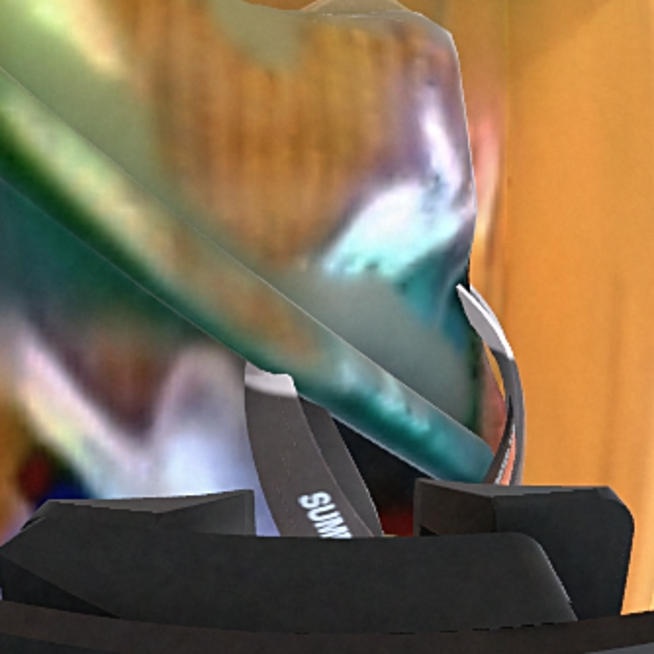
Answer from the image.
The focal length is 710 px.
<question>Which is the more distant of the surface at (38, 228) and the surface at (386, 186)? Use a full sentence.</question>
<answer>Looking at the surface at (38, 228) and the surface at (386, 186), the one further back is the surface at (386, 186).</answer>
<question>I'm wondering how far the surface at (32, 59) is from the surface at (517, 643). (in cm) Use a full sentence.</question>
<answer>The distance from the surface at (517, 643) to the surface at (32, 59) is 14.1 centimetres.</answer>
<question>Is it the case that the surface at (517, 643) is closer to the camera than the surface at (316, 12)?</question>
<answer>Yep</answer>
